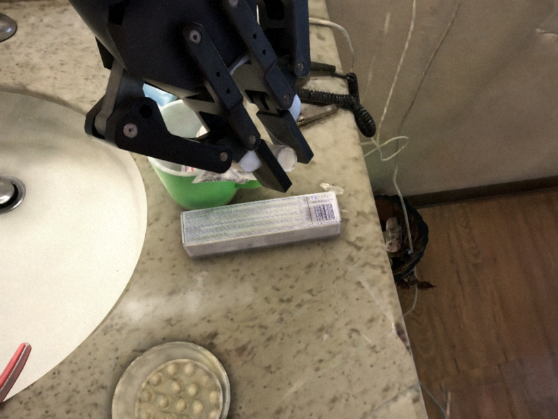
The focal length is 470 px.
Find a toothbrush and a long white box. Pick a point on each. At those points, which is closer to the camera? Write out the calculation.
Toothbrush: at (11, 378), depth ≈ 37.1 cm
Long white box: at (199, 224), depth ≈ 41.8 cm
Comparison: 37.1 < 41.8
Answer: toothbrush
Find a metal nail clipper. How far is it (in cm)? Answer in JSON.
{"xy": [320, 112], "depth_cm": 50.5}
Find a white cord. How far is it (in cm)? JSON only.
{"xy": [413, 21], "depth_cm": 61.6}
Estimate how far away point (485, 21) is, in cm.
74.3
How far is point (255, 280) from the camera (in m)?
0.43
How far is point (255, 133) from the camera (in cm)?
23.2
